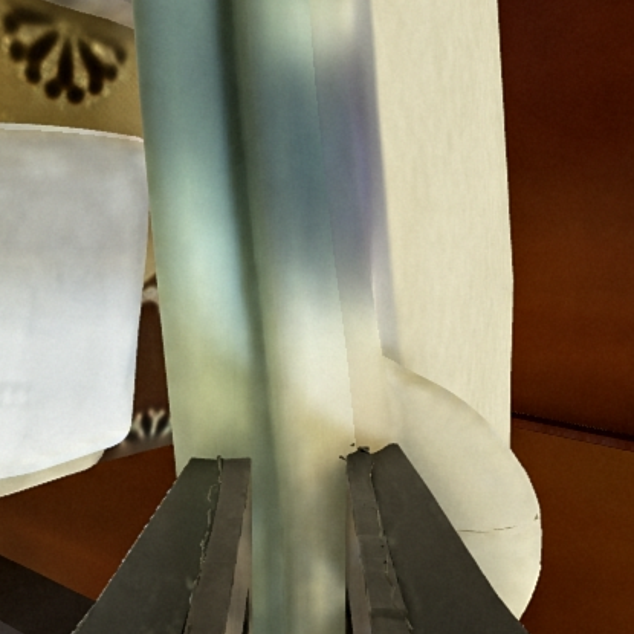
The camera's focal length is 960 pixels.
Tell me the distance from the camera to point 245,23. Report lengths in centimeters.

About 9cm

For this image, is the camera closer to point 141,162 or not, when compared with point 411,361?

No

Which one is farther, camera-wise: point 495,437 or point 524,365?

Point 524,365

How far into the scene is point 0,498, counting from the camera in centimeters?

About 82cm

